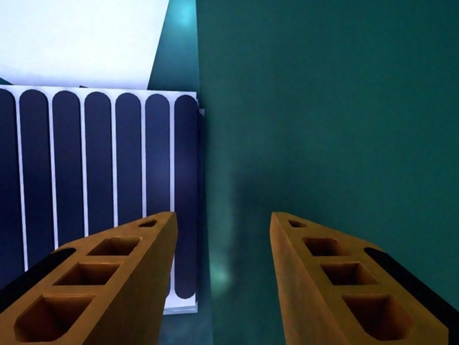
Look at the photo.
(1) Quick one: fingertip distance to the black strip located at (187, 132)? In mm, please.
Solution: 52 millimetres
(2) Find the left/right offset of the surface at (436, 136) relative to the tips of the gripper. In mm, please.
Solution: right 141 millimetres
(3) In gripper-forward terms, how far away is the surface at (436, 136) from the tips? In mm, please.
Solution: 64 millimetres
